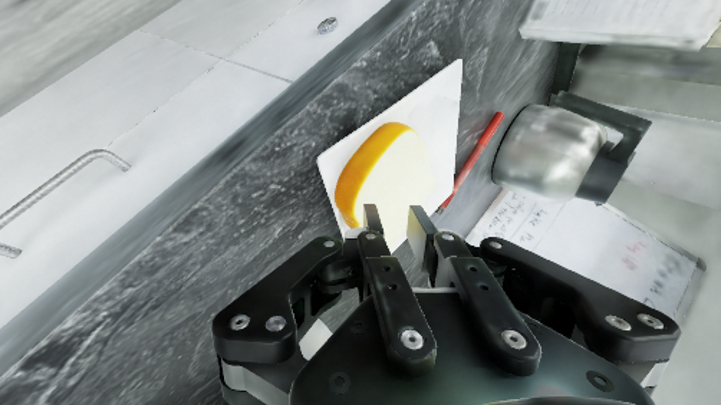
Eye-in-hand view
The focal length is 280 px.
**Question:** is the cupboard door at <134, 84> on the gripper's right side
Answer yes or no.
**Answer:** no

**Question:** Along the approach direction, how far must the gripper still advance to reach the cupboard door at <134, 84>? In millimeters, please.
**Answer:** 283 millimeters

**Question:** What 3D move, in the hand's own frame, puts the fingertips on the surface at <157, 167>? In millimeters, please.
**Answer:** 183 millimeters left / 13 millimeters up / 75 millimeters forward

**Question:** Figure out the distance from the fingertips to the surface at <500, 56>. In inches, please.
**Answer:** 12.2 inches

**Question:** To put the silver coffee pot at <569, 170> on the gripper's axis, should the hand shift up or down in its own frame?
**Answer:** down

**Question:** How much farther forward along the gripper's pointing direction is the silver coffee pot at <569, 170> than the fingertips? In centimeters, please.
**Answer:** 25.0 centimeters

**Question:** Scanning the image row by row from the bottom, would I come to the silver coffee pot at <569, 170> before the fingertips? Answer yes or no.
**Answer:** no

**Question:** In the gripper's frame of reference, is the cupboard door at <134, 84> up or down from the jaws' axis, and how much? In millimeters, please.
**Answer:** 80 millimeters up

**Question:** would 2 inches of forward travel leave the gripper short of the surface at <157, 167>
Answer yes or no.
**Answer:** yes

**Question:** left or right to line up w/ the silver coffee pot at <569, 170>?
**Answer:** right

